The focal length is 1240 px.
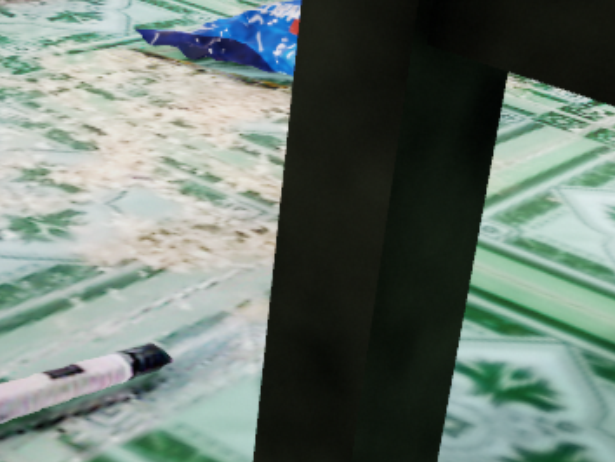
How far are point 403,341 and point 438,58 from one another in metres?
0.085

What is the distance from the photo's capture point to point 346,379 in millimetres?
356

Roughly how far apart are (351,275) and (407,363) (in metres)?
0.038

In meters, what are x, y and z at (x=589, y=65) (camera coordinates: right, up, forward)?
(0.065, 0.038, 0.286)

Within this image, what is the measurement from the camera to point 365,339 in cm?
34.7

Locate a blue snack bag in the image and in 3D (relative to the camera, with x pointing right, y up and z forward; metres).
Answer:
(256, 46), at (-0.041, 0.148, 1.007)

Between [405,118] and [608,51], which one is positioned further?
[405,118]

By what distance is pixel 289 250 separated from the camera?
14.16 inches

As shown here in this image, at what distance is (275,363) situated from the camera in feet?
1.230

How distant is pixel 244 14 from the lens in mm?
1045

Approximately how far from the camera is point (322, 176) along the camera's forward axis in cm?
34.4

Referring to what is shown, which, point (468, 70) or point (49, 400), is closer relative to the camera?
point (468, 70)

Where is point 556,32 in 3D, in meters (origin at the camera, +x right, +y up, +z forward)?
(0.058, 0.046, 0.290)

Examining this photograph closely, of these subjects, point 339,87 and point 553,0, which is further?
point 339,87

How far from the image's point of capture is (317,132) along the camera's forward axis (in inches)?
13.46

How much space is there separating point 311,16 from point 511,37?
0.060 m

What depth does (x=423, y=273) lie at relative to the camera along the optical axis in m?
0.354
